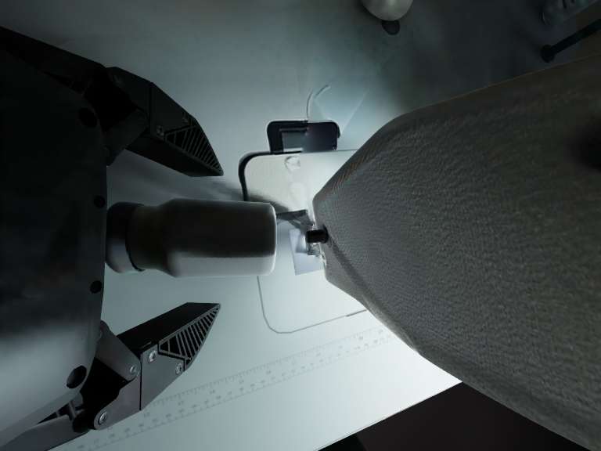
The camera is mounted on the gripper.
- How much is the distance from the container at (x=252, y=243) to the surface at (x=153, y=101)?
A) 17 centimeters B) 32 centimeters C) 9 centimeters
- C) 9 centimeters
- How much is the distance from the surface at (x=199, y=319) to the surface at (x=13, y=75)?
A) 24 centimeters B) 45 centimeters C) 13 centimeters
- C) 13 centimeters
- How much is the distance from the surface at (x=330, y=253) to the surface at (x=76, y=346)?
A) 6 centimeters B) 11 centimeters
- B) 11 centimeters
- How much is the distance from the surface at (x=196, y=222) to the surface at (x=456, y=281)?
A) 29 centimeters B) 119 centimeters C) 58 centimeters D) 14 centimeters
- D) 14 centimeters
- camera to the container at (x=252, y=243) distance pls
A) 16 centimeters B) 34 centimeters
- A) 16 centimeters
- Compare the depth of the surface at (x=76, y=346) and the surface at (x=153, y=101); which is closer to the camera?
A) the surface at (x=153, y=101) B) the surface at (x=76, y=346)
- B) the surface at (x=76, y=346)
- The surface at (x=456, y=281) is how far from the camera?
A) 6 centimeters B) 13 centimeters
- A) 6 centimeters
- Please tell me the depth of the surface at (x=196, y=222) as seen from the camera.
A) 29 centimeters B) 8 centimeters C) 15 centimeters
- C) 15 centimeters
